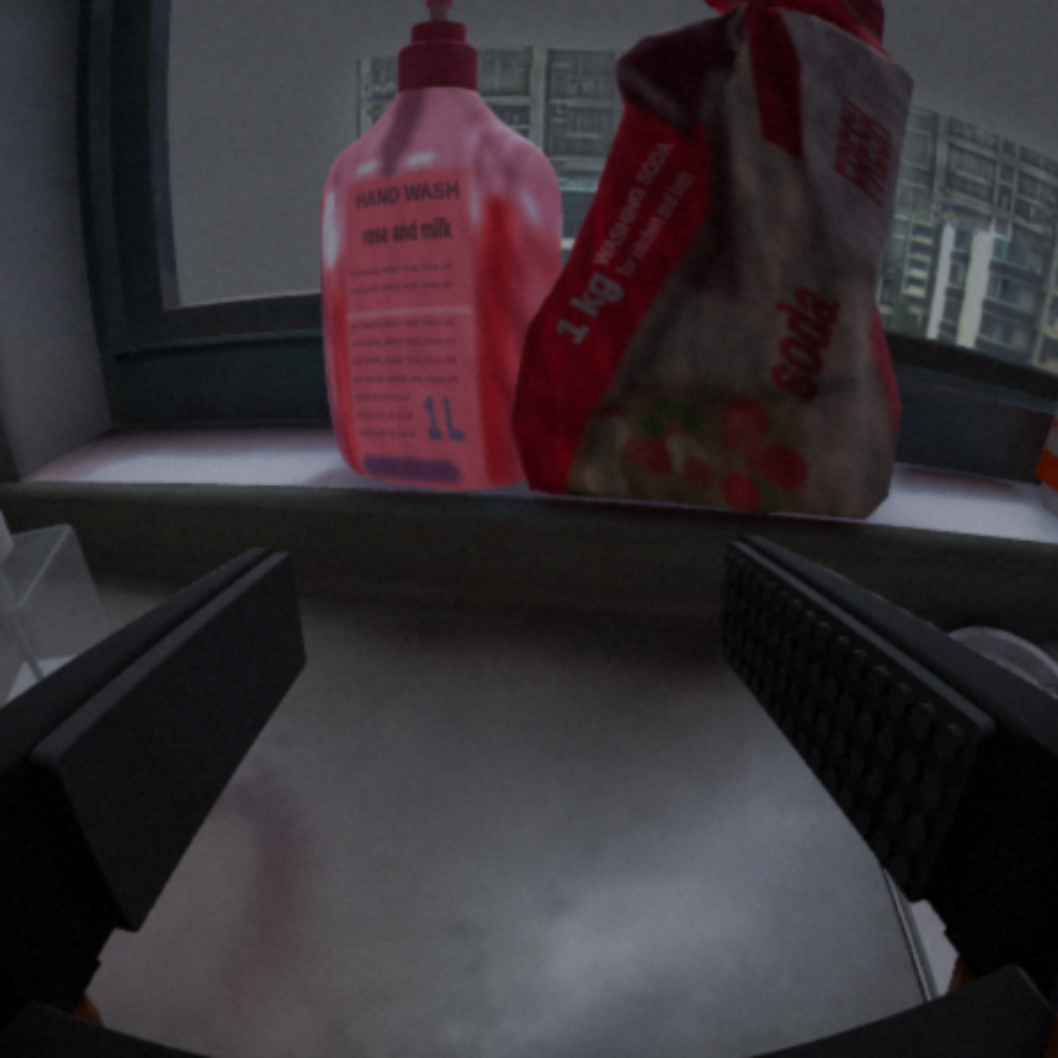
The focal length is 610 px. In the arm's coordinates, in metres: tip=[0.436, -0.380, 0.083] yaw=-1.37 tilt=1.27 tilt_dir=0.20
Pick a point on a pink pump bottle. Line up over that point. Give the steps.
Pink pump bottle: at (440, 175)
Going straight down, the gripper lands at: (510, 879)
Offset right in the image ≈ -0.026 m
Offset up in the image ≈ 0.162 m
Image right, in the arm's axes = (cos(yaw), sin(yaw)) = (cos(-1.37), sin(-1.37)) = (0.199, -0.980)
Image up, in the arm's axes = (-sin(yaw), cos(yaw)) = (0.980, 0.199)
Move = offset right × image right + offset up × image up = -0.026 × (0.199, -0.980) + 0.162 × (0.980, 0.199) = (0.154, 0.058) m
New position = tip + move = (0.436, -0.380) + (0.154, 0.058) = (0.590, -0.322) m
Length of the move = √(0.154² + 0.058²) = 0.165 m
Already lined up (within 0.02 m)? 0.165 ≥ 0.02, so no
